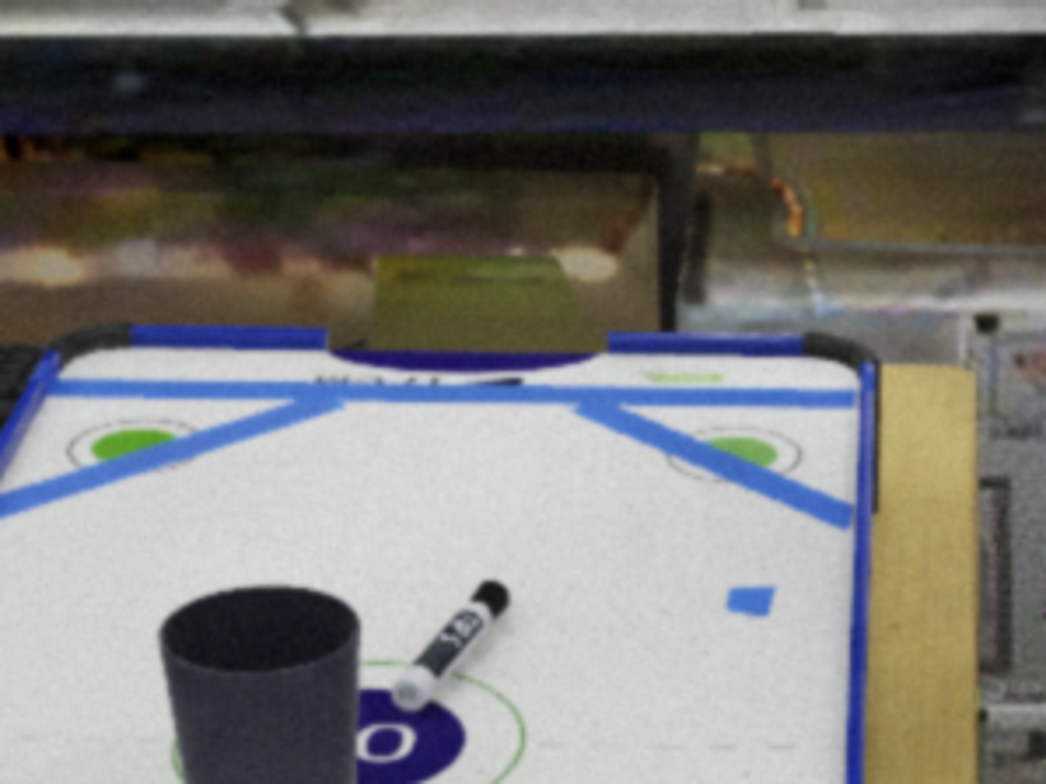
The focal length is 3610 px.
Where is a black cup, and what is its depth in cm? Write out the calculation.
Position in the image: (243, 729)
Endpoints: (174, 740), (355, 740)
Apparent size = 355 − 174 = 181 px
Real size ≈ 7.9 cm
Distance = focal length × real size ÷ apparent size = 3610 × 7.9 ÷ 181 = 157.6 cm
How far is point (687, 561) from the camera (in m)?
1.934
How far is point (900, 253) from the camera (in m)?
2.767
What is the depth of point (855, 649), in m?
1.817
